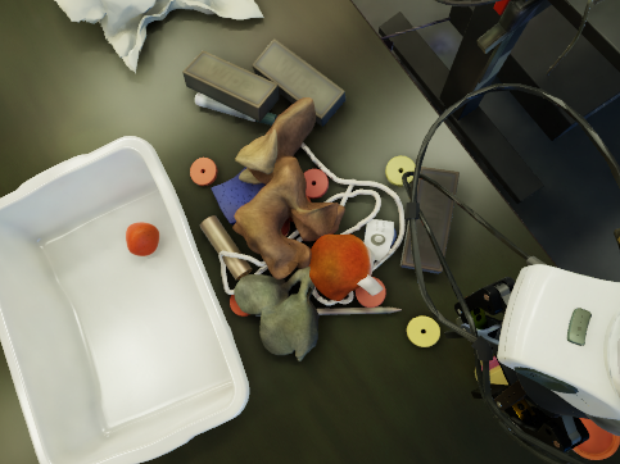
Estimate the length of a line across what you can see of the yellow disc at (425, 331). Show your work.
Actual size ≈ 4.0 cm
Edge pixels: (406, 331), (439, 331)
Apparent size = 439 - 406 = 33 px
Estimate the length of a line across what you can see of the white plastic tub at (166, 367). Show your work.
Actual size ≈ 37.2 cm
Edge pixels: (45, 170), (159, 456)
Apparent size = √((159 - 45)² + (456 - 170)²) = 308 px
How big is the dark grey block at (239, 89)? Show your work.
Actual size ≈ 13.0 cm
Edge pixels: (188, 65), (273, 105)
Apparent size = √((273 - 188)² + (105 - 65)²) = 94 px
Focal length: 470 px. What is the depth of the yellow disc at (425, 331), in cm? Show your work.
Distance = focal length · actual size / apparent size = 470 · 4.0 / 33 = 57.0 cm
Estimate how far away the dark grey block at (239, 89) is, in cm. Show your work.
Distance = focal length · actual size / apparent size = 470 · 13.0 / 94 = 65.0 cm
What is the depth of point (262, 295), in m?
0.601
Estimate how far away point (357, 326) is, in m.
0.602
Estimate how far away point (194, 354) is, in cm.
63.3
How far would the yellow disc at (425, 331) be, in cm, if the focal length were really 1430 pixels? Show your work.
Distance = focal length · actual size / apparent size = 1430 · 4.0 / 33 = 173.3 cm
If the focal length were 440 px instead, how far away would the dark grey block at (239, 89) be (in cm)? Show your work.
Distance = focal length · actual size / apparent size = 440 · 13.0 / 94 = 60.9 cm
